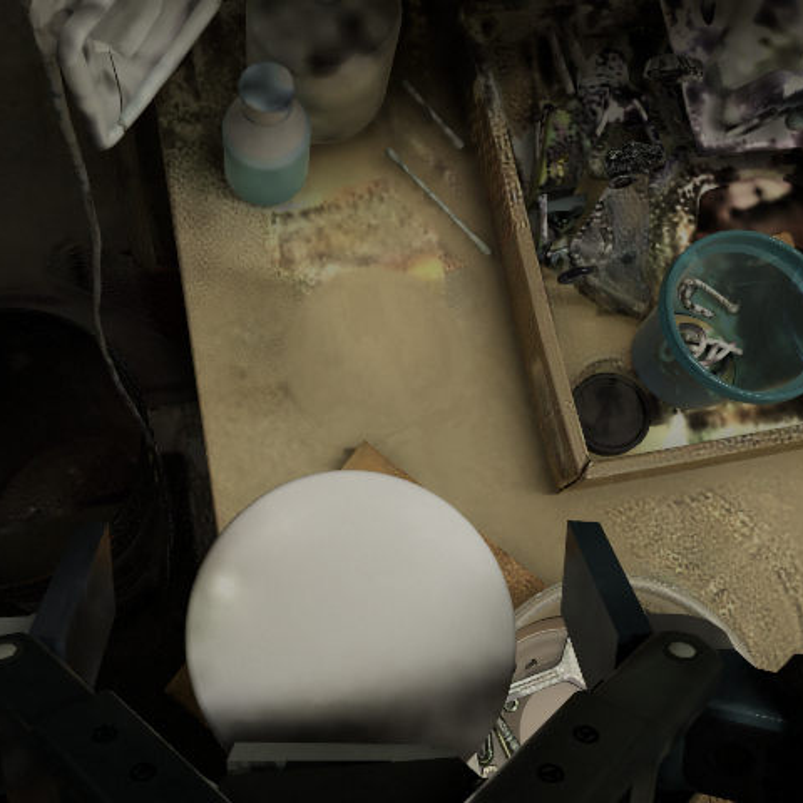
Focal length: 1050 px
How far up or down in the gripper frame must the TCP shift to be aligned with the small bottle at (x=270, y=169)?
0.017m up

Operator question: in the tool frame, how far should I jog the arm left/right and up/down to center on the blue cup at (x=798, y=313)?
0.205m right / 0.038m down

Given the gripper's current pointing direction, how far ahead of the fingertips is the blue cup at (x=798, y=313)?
roughly 0.255m

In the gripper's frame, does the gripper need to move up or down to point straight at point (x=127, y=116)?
up

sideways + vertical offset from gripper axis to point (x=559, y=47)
0.113m right / 0.064m up

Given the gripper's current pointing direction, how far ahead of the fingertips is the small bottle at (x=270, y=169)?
roughly 0.293m

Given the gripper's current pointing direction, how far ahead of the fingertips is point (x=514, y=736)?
roughly 0.157m

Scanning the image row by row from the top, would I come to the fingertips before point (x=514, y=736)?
yes

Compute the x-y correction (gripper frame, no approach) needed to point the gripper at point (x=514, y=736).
0.074m right / 0.188m down

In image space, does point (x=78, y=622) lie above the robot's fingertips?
no

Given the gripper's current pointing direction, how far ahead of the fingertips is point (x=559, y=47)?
roughly 0.365m

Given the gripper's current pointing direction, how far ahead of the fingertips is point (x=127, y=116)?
roughly 0.121m

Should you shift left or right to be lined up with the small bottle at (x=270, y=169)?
left

